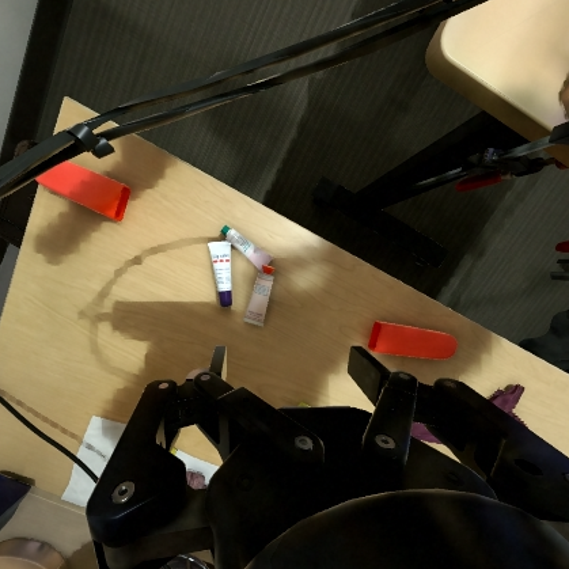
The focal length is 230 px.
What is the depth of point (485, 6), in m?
0.239
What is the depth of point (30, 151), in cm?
7.7
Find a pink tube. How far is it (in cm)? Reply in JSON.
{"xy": [255, 308], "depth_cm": 30.1}
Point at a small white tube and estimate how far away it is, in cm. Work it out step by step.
Position in the image: (242, 242)
Opposite edges: (223, 226), (267, 264)
Size in pixels = √((267 − 223)² + (264 − 226)²) = 58 px
Real size ≈ 7.1 cm
Distance from the camera = focal length × real size ÷ size in pixels = 230 × 7.1 ÷ 58 = 28.2 cm
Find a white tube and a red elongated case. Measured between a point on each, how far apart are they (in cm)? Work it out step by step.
White tube: pixel (219, 253), depth ≈ 28.6 cm
Red elongated case: pixel (380, 334), depth ≈ 29.8 cm
Difference across the image ≈ 23.5 cm
Depth difference = 29.8 − 28.6 = 1.2 cm
Distance = √(difference across the image² + depth difference²) = √(23.5² + 1.2²) = 23.5 cm
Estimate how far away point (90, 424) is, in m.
0.346
